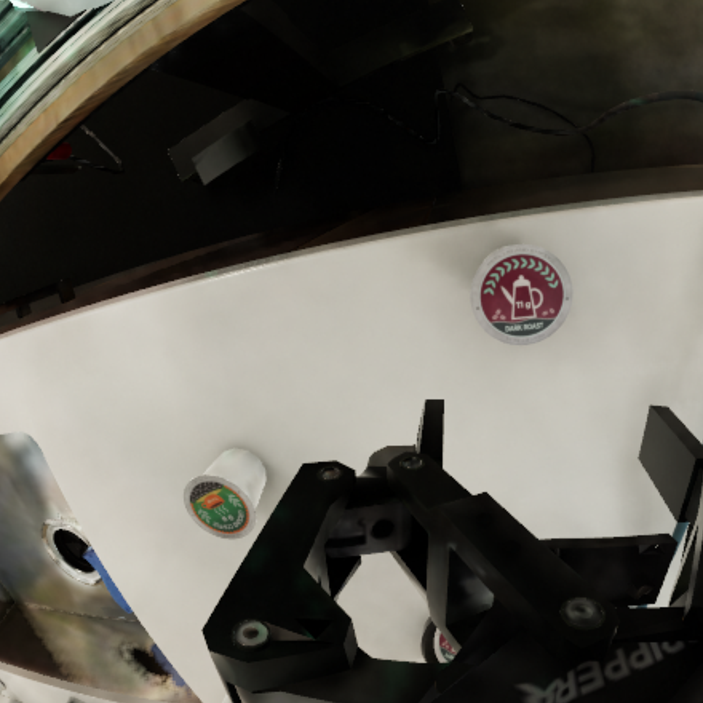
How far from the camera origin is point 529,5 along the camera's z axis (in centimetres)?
89.5

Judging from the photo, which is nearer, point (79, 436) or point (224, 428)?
point (224, 428)

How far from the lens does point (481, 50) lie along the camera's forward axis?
3.129 ft

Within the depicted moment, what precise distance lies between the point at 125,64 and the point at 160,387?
0.259 metres

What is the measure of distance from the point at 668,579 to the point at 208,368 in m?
0.389

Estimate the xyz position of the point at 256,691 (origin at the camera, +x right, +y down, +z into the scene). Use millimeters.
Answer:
(-17, 52, 67)

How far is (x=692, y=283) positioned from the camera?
25.4cm

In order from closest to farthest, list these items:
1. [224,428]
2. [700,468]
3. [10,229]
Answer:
[700,468] < [224,428] < [10,229]

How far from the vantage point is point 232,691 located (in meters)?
0.073

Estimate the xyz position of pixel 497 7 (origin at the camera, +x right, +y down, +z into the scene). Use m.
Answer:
(0.285, -0.759, 0.911)

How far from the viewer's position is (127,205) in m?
1.212

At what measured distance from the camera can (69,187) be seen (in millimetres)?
1225

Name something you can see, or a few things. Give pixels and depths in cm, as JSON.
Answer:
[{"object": "white coffee pod", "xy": [508, 293], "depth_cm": 23.3}]

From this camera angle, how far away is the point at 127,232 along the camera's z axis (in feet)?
4.058

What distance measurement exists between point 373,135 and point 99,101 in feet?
2.526

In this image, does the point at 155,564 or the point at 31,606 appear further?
the point at 31,606

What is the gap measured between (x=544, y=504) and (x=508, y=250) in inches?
7.45

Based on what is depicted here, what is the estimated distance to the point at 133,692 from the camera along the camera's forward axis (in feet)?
1.849
